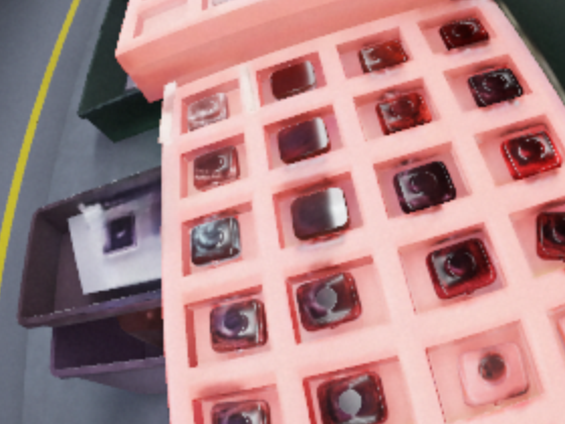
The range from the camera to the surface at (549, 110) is 320 millimeters.
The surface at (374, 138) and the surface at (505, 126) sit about 102 millimeters from each other.
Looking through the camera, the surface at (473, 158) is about 323 millimeters away.
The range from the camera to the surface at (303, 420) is 276 millimeters.
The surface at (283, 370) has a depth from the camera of 296 millimeters.
